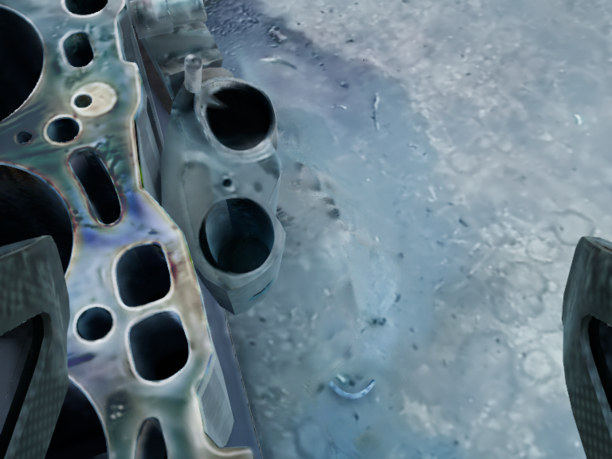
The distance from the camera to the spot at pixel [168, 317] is 22.6 cm.
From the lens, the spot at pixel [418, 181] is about 53.6 cm away.
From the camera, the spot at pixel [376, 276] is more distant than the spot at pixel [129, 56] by 18.5 cm.
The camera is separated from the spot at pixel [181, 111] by 31.9 cm.
